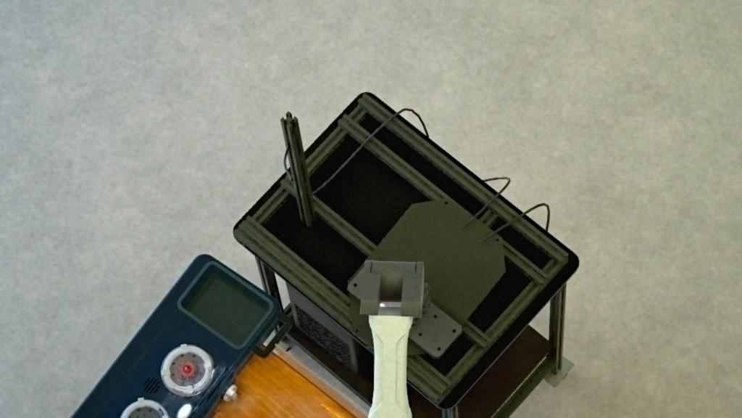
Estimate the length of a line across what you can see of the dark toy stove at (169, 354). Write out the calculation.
Real span ~ 18.4 cm
Endpoints: (138, 330), (223, 397)
Span in pixels = sqrt((223 - 138)**2 + (397 - 330)**2) = 108 px
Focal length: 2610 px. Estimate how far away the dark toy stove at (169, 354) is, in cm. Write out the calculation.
Distance from the camera = focal length * real span / span in pixels = 2610 * 18.4 / 108 = 444.7 cm
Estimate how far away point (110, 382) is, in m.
4.331
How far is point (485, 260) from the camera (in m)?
4.394
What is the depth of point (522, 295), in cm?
441.2
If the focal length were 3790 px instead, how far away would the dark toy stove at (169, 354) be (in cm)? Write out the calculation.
Distance from the camera = focal length * real span / span in pixels = 3790 * 18.4 / 108 = 645.7 cm
